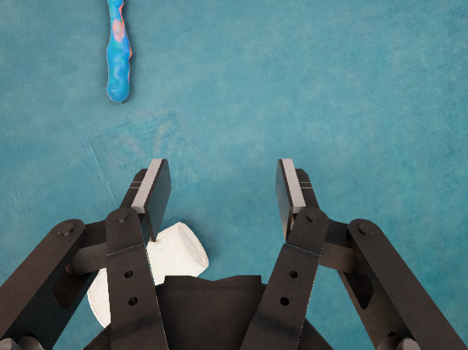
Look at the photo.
Prompt: Find the left/right offset of the surface at (170, 9) relative to the tips of the gripper. Give it in cm. Roughly is fine. Positive means right.
Response: -6

Prompt: Can you tell me the distance from the gripper's fingers to the surface at (443, 257) (cm)? Roughly is fine.
Response: 31

Prompt: How much approach distance remains between the fingertips and the surface at (170, 9) (cm)? Roughly is fine.
Response: 18

